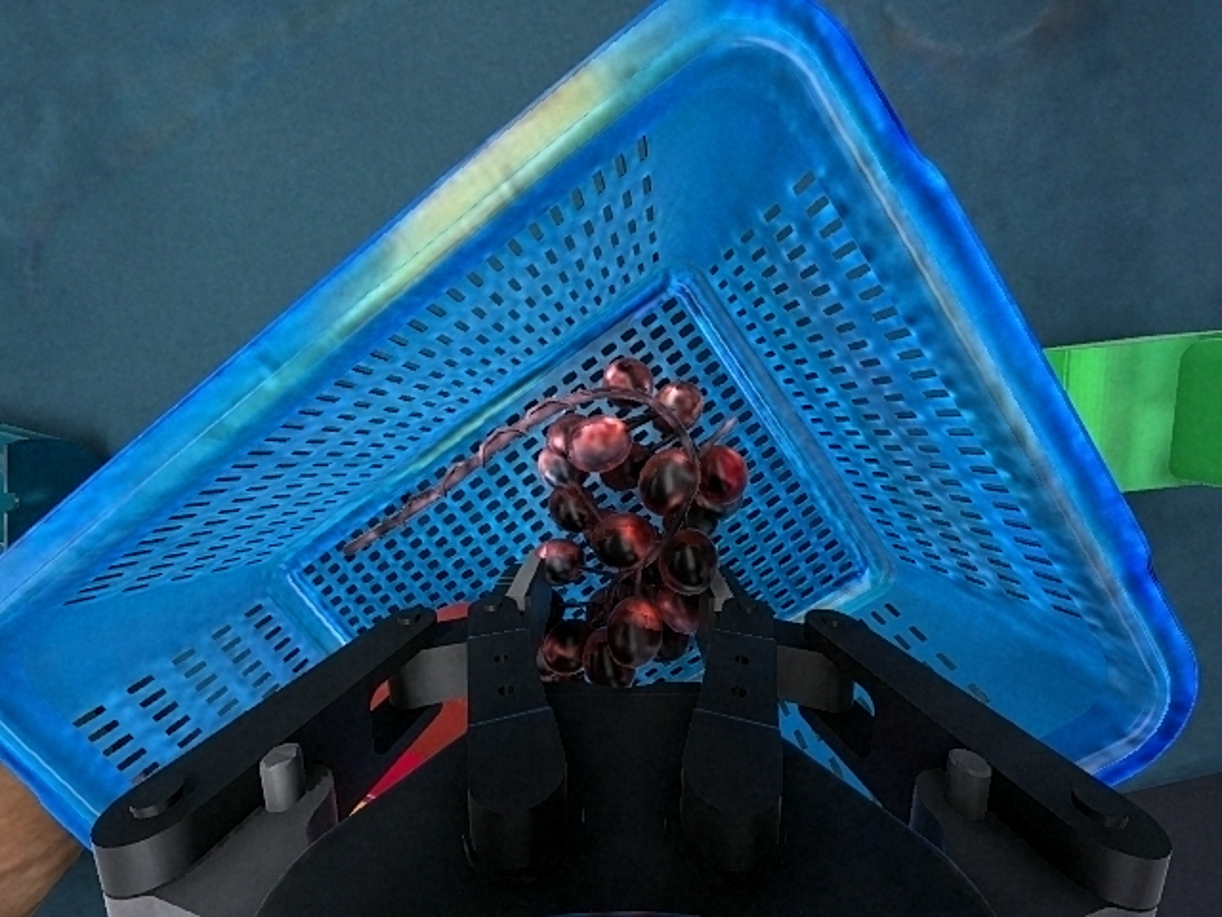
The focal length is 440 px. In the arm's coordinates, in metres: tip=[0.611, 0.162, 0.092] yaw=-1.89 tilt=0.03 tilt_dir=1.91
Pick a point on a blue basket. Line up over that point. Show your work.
Blue basket: at (709, 161)
Going straight down, the gripper lands at: (620, 512)
Offset right in the image ≈ 0.029 m
Offset up in the image ≈ 0.137 m
Image right, in the arm's axes = (cos(yaw), sin(yaw)) = (cos(-1.89), sin(-1.89)) = (-0.314, -0.949)
Image up, in the arm's axes = (-sin(yaw), cos(yaw)) = (0.949, -0.314)
Move = offset right × image right + offset up × image up = 0.029 × (-0.314, -0.949) + 0.137 × (0.949, -0.314) = (0.121, -0.071) m
Target = tip + move = (0.611, 0.162) + (0.121, -0.071) = (0.732, 0.091) m
Length of the move = √(0.121² + (-0.071)²) = 0.140 m
Already lined up (within 0.02 m)? 0.140 ≥ 0.02, so no
